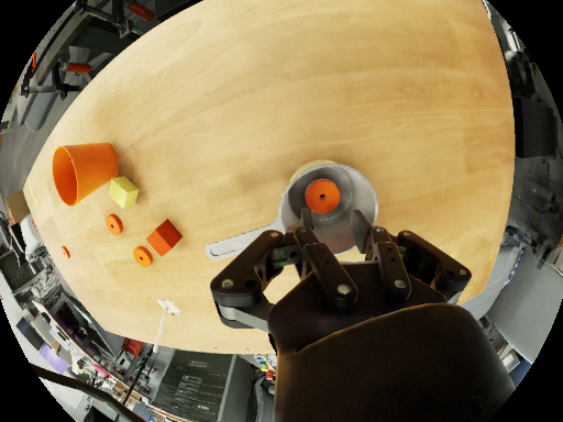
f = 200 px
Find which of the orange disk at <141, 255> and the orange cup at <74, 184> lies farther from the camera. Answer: orange disk
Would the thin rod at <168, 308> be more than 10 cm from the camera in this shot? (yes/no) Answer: Yes
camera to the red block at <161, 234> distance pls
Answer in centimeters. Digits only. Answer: 22.0
